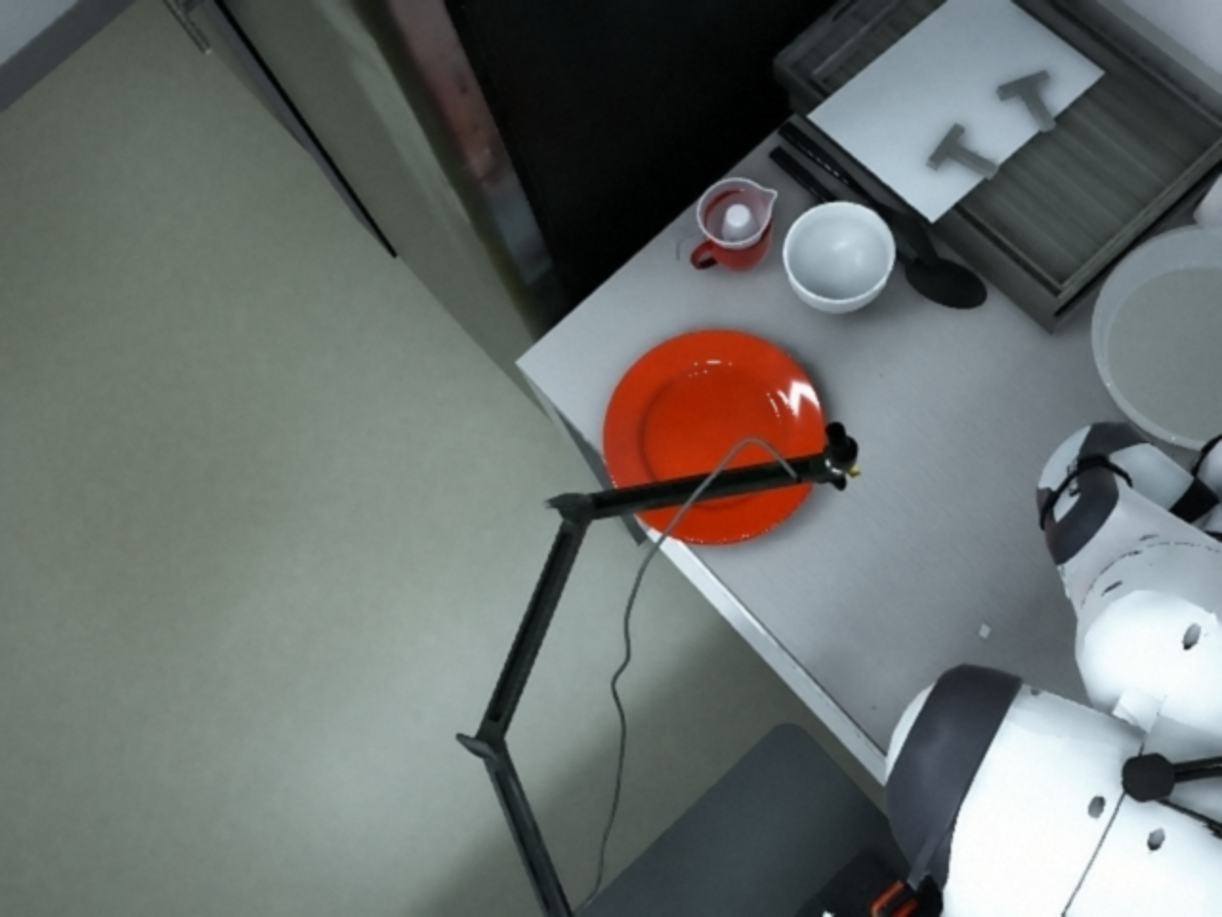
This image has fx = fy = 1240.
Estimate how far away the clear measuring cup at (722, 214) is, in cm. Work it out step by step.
Real span ≈ 8.1 cm
Edges: (717, 183), (729, 248)
Span in the image = √((729 - 717)² + (248 - 183)²) = 66 px
Depth = focal length · real span / span in the image = 1240 · 8.1 / 66 = 152.2 cm
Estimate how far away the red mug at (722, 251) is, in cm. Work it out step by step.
Real span ≈ 10.1 cm
Edges: (689, 260), (771, 240)
Span in the image = √((771 - 689)² + (260 - 240)²) = 84 px
Depth = focal length · real span / span in the image = 1240 · 10.1 / 84 = 149.1 cm
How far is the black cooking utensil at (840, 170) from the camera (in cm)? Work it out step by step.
Real span ≈ 26.6 cm
Edges: (785, 122), (939, 257)
Span in the image = √((939 - 785)² + (257 - 122)²) = 205 px
Depth = focal length · real span / span in the image = 1240 · 26.6 / 205 = 160.9 cm
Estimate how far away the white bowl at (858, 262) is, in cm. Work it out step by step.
Real span ≈ 13.1 cm
Edges: (813, 305), (862, 206)
Span in the image = √((862 - 813)² + (305 - 206)²) = 110 px
Depth = focal length · real span / span in the image = 1240 · 13.1 / 110 = 147.7 cm
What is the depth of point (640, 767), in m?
2.30
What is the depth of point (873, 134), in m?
1.47
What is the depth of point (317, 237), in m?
2.70
